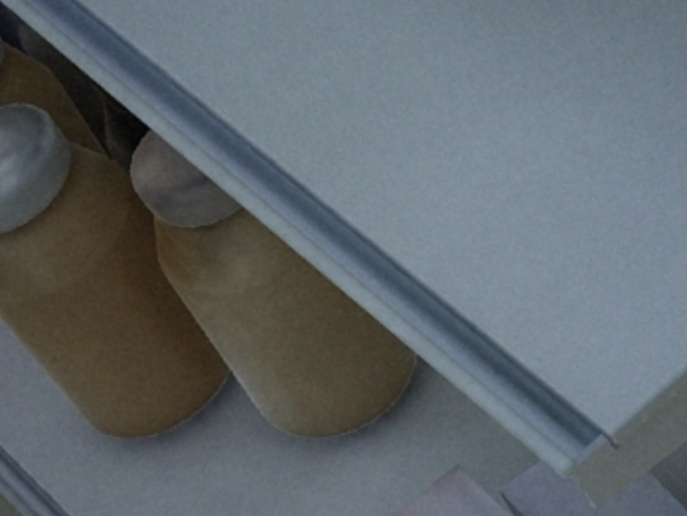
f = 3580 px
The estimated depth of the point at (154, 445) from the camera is 122.3 centimeters.
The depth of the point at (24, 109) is 116.6 centimeters.
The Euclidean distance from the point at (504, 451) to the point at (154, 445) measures 13.3 centimeters.
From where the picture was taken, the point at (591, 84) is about 73.8 centimeters away.
